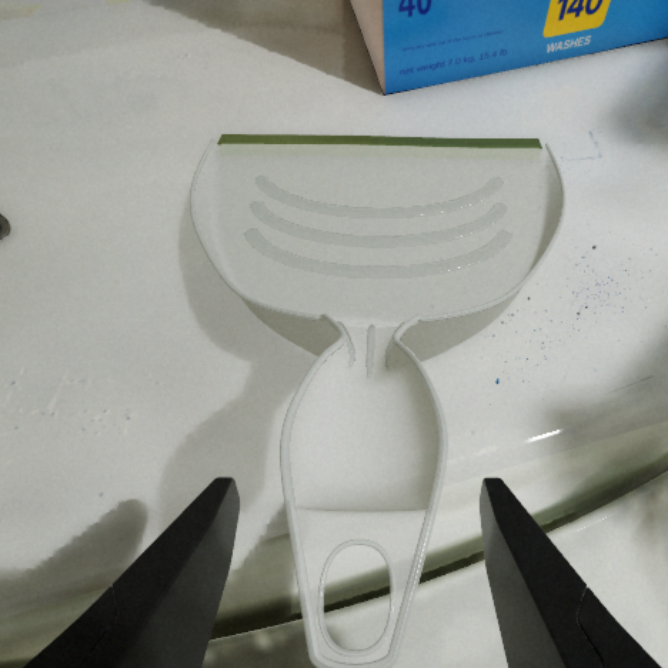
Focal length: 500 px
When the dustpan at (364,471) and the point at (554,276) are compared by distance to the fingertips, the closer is the dustpan.
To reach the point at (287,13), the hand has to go left.
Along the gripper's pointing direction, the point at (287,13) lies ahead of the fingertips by 0.404 metres.
